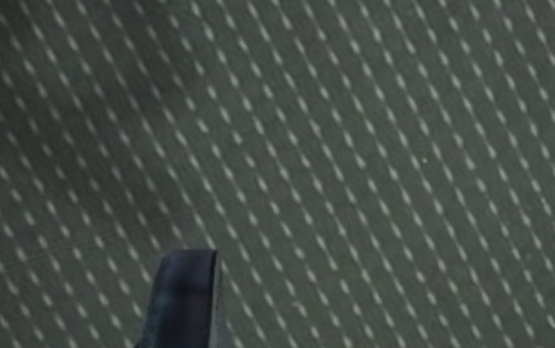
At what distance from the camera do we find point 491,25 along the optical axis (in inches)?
52.30

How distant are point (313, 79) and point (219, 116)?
4.15 inches

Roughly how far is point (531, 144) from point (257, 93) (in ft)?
0.965

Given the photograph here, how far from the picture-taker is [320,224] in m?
1.344

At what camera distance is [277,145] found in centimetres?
133.5

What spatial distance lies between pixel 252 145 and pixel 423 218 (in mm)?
196

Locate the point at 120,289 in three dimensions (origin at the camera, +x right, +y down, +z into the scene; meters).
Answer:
(-0.164, 0.121, 1.346)

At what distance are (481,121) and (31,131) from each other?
1.539 ft

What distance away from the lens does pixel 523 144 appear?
52.78 inches

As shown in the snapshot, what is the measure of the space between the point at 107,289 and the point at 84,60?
24.0 centimetres

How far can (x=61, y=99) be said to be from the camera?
1.326 meters

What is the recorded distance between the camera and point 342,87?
1.331m

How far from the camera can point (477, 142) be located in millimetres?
1340

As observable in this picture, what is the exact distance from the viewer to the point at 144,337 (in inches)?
5.29

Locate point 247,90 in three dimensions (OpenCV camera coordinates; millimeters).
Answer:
(-31, -87, 1329)

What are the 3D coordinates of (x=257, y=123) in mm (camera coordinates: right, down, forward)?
(-21, -52, 1333)

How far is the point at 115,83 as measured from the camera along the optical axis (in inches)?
52.20
